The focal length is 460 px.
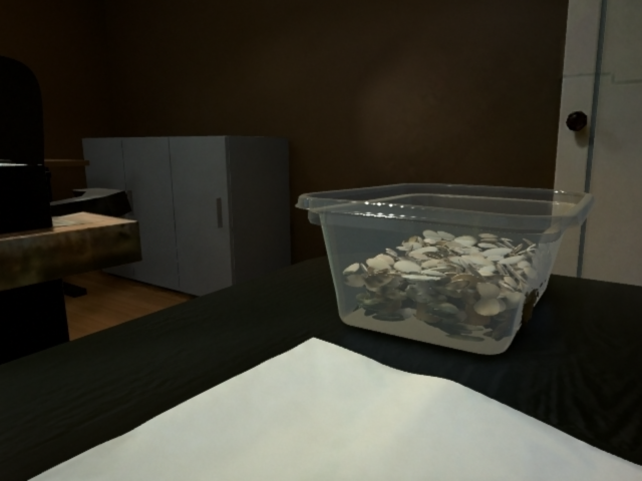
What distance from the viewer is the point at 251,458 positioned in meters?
0.151

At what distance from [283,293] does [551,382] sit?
183 mm

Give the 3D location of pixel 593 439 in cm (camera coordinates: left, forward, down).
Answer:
(-9.7, 15.8, 7.1)

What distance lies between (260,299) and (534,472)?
20.8 centimetres

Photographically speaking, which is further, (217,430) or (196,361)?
(196,361)

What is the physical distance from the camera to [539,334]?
0.814ft

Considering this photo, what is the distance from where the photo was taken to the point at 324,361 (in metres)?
0.209

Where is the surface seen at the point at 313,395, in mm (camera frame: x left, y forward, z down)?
(3, 186, 63)

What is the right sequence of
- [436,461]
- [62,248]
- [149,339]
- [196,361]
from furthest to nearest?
[62,248] → [149,339] → [196,361] → [436,461]

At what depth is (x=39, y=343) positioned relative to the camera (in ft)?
0.917

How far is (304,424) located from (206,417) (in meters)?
0.036

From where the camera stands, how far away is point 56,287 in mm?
283

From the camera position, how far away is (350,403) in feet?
0.587

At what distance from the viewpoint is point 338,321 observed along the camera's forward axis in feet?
0.892

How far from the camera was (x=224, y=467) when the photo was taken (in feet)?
0.482

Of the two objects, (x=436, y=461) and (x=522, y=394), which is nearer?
(x=436, y=461)

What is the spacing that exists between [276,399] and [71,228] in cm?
18.1
